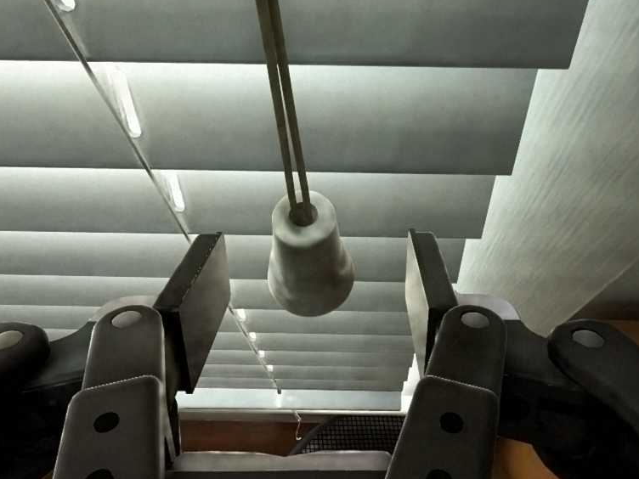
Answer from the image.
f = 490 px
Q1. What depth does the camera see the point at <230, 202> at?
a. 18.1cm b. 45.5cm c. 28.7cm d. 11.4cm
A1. a

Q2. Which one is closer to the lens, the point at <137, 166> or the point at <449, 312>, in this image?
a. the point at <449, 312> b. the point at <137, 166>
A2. a

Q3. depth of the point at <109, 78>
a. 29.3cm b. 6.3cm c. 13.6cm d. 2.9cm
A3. c

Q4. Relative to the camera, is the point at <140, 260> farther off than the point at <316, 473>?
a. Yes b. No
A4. a

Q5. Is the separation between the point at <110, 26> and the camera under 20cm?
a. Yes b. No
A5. a

